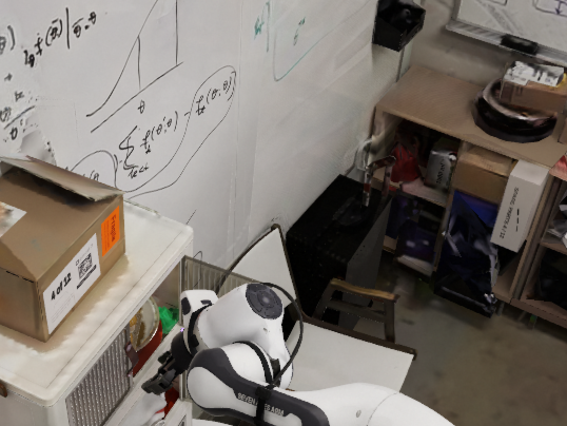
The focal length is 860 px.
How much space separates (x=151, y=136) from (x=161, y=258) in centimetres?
51.3

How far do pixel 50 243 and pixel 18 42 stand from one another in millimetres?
380

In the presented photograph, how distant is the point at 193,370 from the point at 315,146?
1.816 meters

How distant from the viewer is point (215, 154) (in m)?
2.369

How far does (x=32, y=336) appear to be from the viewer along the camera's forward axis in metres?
1.443

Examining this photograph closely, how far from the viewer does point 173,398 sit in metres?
2.014

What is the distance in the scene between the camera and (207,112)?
7.330 feet

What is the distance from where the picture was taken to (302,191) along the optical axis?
10.147 feet

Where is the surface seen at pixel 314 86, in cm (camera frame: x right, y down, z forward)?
(10.0, -40.7, 281.1)

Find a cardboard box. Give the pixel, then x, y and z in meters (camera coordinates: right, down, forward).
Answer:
(73,233), at (-0.349, 0.034, 1.421)

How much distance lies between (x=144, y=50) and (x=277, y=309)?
0.786 metres

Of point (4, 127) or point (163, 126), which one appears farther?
point (163, 126)

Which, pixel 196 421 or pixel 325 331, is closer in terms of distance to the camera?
pixel 196 421

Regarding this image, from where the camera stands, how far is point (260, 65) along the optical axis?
2.407 metres

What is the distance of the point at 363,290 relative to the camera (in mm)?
2911

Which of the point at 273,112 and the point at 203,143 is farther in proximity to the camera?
the point at 273,112

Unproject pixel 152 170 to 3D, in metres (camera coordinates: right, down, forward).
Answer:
(-0.320, -0.104, 2.100)

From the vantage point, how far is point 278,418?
1211 mm
